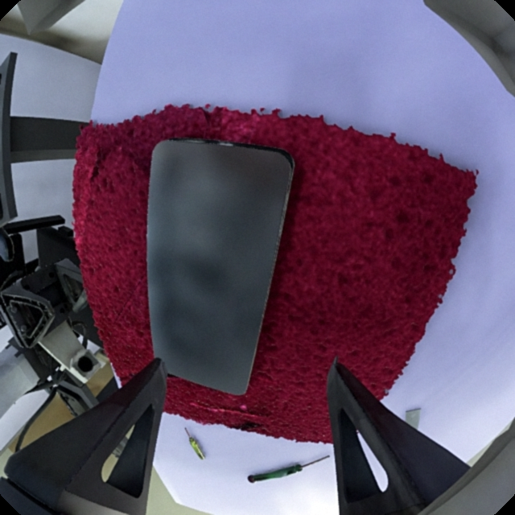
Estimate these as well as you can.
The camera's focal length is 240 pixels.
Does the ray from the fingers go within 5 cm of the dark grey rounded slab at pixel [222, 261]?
yes

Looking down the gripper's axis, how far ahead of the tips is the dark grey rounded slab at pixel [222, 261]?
About 4.6 cm.

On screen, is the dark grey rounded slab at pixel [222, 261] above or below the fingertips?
In the image, the dark grey rounded slab at pixel [222, 261] is above the fingertips.

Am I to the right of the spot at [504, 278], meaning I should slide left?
no

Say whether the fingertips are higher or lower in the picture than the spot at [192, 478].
The fingertips are higher in the picture.

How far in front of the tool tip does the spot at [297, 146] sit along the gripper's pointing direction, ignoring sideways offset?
Estimated 6.1 cm.

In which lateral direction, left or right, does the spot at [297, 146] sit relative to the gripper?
The answer is right.

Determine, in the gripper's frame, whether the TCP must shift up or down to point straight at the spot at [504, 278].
It's up.

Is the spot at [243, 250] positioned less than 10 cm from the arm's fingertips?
yes

